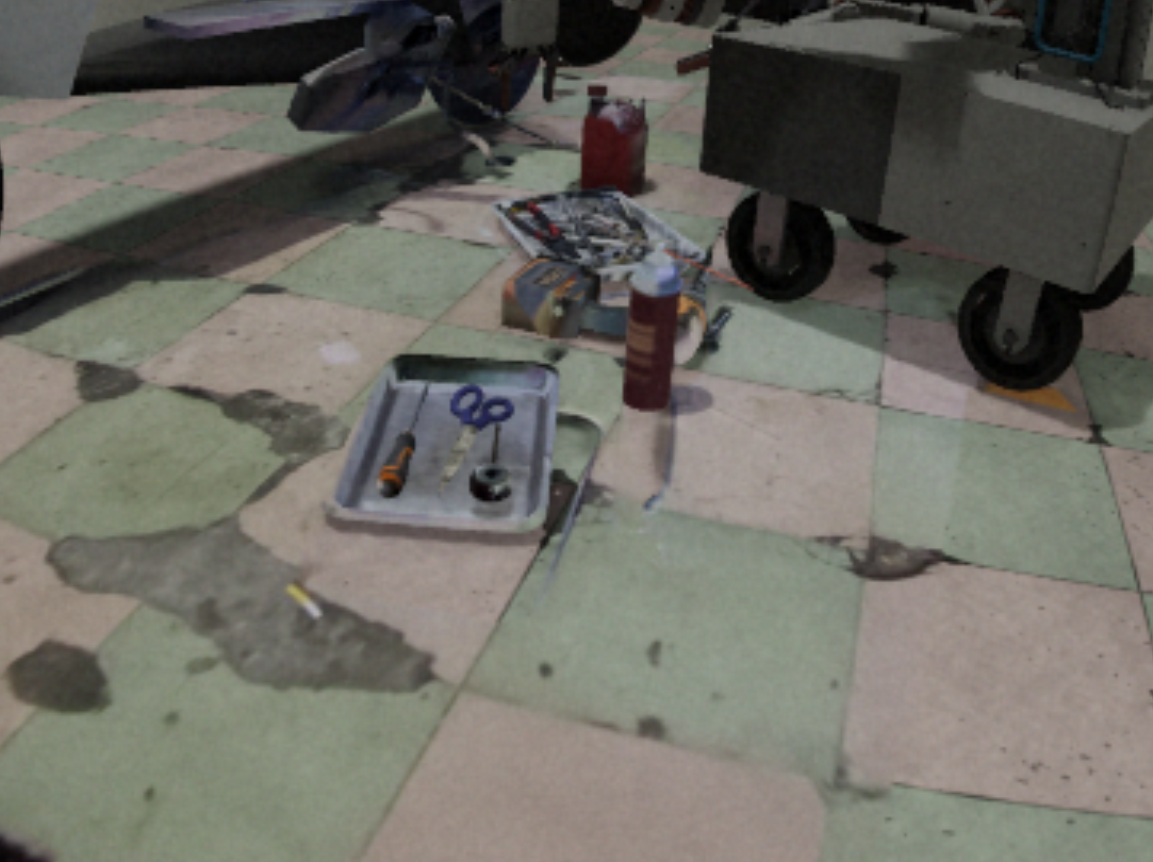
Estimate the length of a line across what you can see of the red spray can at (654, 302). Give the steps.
Real span ~ 19.9 cm
Edge pixels: (647, 411), (658, 242)
Span in the image = sqrt((658 - 647)**2 + (411 - 242)**2) = 169 px
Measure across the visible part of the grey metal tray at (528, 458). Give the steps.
Real span ~ 21.5 cm
Edge pixels: (351, 433), (552, 450)
Span in the image = sqrt((552 - 351)**2 + (450 - 433)**2) = 202 px
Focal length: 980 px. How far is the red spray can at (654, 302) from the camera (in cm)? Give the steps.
Distance from the camera = focal length * real span / span in the image = 980 * 19.9 / 169 = 115.4 cm
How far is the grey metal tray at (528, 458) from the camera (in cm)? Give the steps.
Distance from the camera = focal length * real span / span in the image = 980 * 21.5 / 202 = 104.3 cm
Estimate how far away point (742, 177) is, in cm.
129.7
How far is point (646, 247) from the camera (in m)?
1.532
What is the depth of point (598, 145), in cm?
178.3
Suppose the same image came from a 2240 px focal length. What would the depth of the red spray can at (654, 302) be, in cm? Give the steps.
Distance from the camera = focal length * real span / span in the image = 2240 * 19.9 / 169 = 263.8 cm
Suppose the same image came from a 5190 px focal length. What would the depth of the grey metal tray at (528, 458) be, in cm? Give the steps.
Distance from the camera = focal length * real span / span in the image = 5190 * 21.5 / 202 = 552.4 cm
